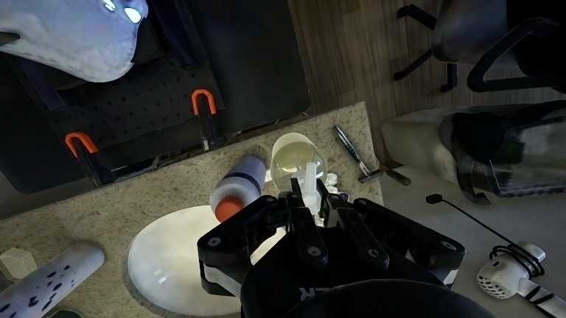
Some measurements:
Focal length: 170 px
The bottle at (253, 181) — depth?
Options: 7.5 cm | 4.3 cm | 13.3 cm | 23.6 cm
23.6 cm

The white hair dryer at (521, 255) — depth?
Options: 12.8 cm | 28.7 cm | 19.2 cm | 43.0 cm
43.0 cm

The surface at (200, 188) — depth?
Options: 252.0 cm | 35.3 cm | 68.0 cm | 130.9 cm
35.3 cm

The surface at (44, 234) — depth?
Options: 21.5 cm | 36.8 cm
36.8 cm

